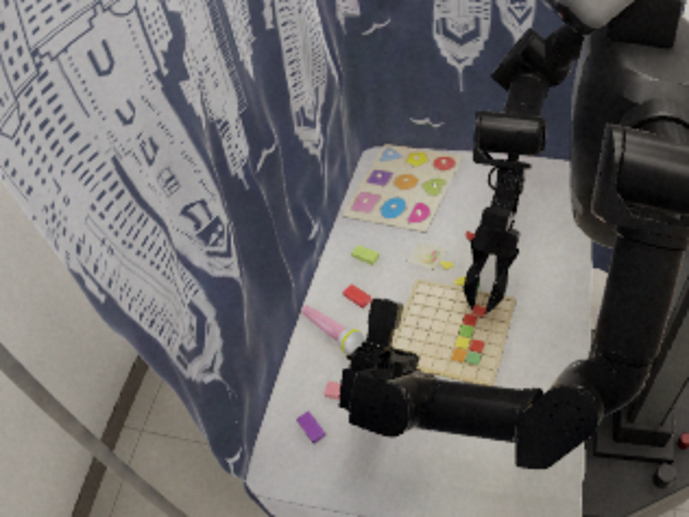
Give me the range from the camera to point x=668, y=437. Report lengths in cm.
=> 129 centimetres
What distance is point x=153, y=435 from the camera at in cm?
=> 200 centimetres
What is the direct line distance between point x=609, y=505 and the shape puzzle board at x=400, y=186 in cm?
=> 95 centimetres
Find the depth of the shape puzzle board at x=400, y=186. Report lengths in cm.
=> 149 centimetres
